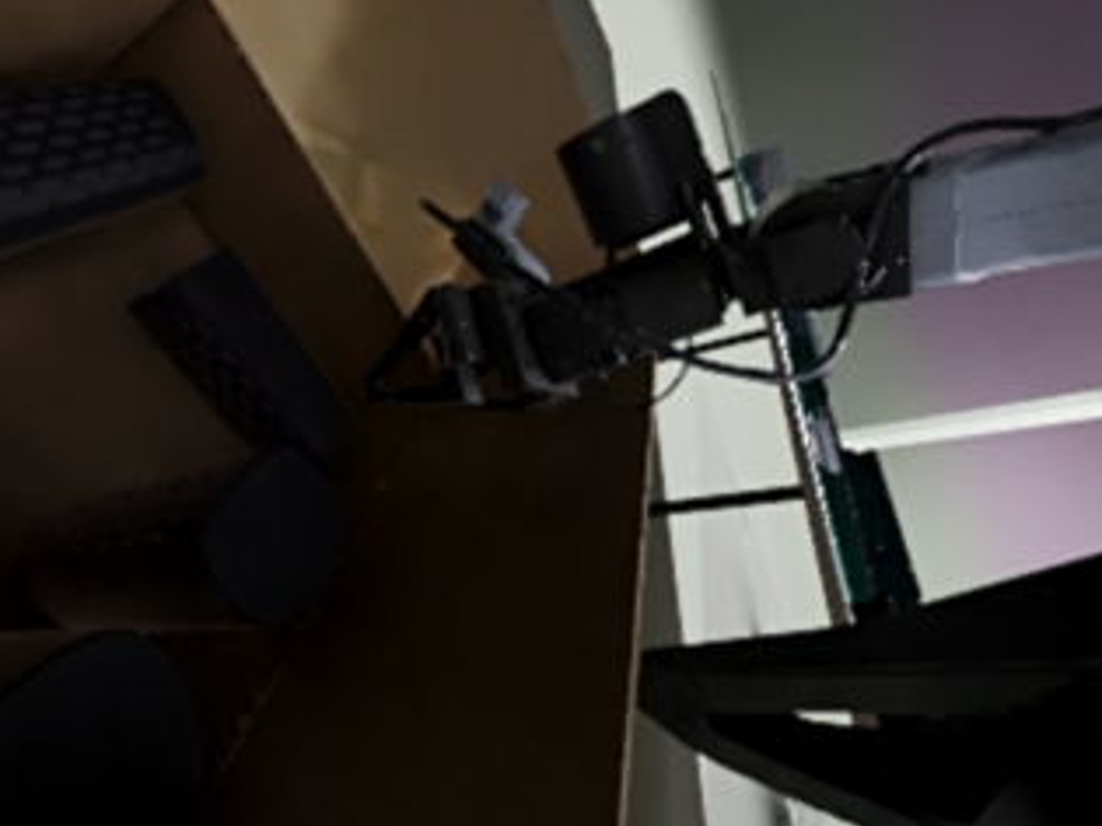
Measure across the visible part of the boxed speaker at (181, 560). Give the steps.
Real size ≈ 22.4 cm
Opposite edges: (28, 598), (346, 521)
Size in the image = sqrt((346 - 28)^2 + (598 - 521)^2) = 327 px
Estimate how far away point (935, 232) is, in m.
0.24
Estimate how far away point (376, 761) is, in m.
0.27
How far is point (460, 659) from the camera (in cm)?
29.5
